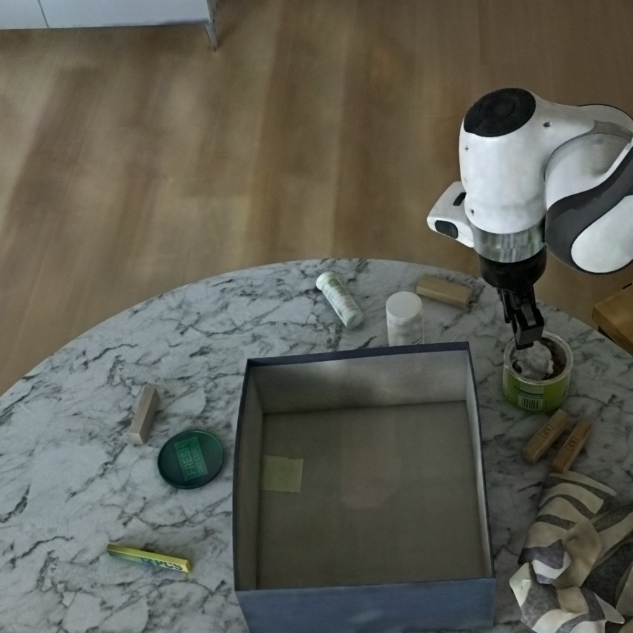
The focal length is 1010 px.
<question>Depth estimate for the small yellow-green box seen at column 138, row 554, please. Answer in feet.</question>
<answer>about 3.8 ft</answer>
<question>Distance of pixel column 41, row 369 from camera < 2 ft? Return a boolean.</question>
<answer>false</answer>
<question>Estimate the distance that separates the open box seen at column 390, row 525 and the wooden block seen at column 449, row 297. Answer in feet.</question>
<answer>about 1.1 ft</answer>
<question>distance the small yellow-green box seen at column 138, row 554 and the white tube seen at column 324, row 284
Answer in feet.</question>
<answer>about 1.5 ft</answer>
